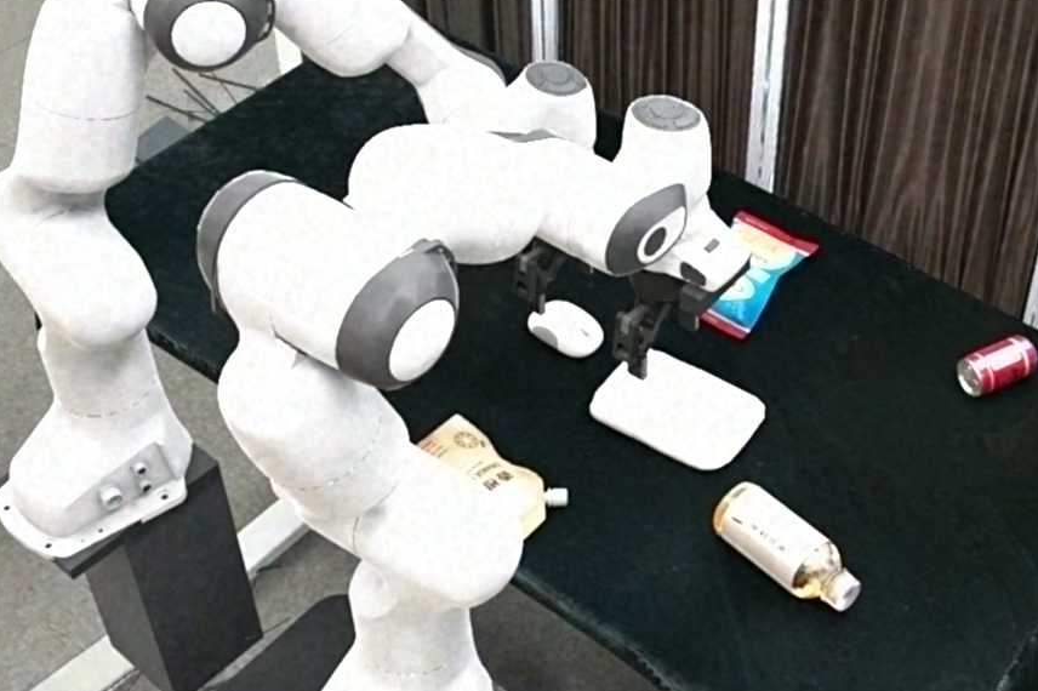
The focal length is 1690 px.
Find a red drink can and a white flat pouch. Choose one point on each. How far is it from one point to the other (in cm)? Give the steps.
Red drink can: at (997, 357), depth ≈ 210.3 cm
White flat pouch: at (667, 418), depth ≈ 205.4 cm
Offset in the image plane ≈ 41.5 cm
Depth offset = 210.3 - 205.4 = 4.9 cm
Straight-line distance = √(offset in the image plane² + depth offset²) = √(41.5² + 4.9²) = 41.8 cm
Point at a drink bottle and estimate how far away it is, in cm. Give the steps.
Location: (786, 534)
Edges: (723, 499), (831, 583)
Size in the image = √((831 - 723)² + (583 - 499)²) = 137 px
Real size ≈ 15.5 cm
Depth = focal length · real size / size in the image = 1690 · 15.5 / 137 = 191.2 cm
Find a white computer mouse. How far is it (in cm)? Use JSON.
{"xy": [571, 338], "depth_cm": 213.8}
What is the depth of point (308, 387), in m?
1.275
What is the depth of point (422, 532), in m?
1.464
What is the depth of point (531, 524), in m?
1.947
